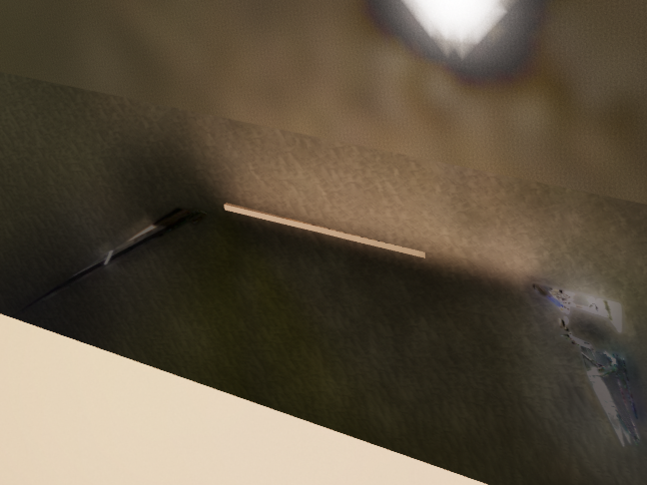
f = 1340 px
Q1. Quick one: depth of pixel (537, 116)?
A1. Around 3.22 m.

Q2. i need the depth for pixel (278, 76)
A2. Around 3.66 m.

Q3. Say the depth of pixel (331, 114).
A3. Around 3.60 m.

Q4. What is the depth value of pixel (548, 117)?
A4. Around 3.20 m.

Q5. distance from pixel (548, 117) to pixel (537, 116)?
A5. Around 0.03 m.

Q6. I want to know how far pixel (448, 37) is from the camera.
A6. Around 3.27 m.

